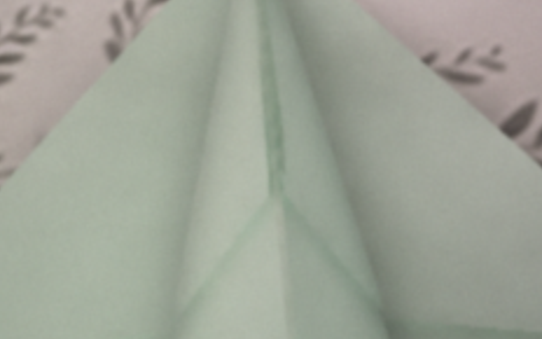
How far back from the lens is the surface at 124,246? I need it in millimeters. Looks like 194 millimeters.
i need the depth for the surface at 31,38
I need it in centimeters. The camera is 22.6 centimeters from the surface at 31,38.
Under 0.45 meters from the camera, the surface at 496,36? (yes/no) Yes.
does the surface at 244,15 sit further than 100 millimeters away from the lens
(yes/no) Yes.
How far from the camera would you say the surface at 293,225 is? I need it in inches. It's about 6.8 inches away.
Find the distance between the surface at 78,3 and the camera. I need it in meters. Close to 0.232 meters.
